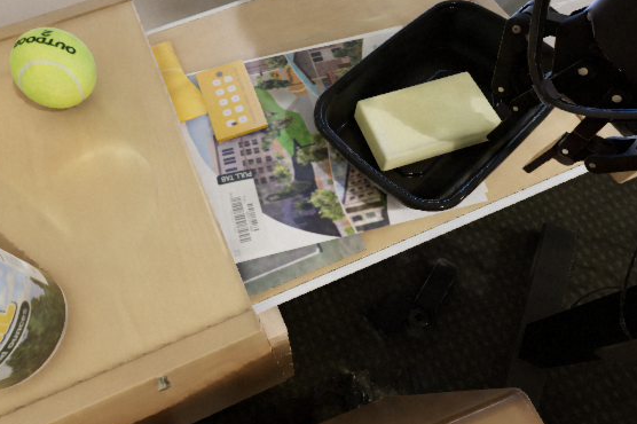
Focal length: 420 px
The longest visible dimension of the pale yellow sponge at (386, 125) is 0.116 metres.
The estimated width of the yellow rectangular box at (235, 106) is 0.052 metres.
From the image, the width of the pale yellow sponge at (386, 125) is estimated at 0.070 metres.
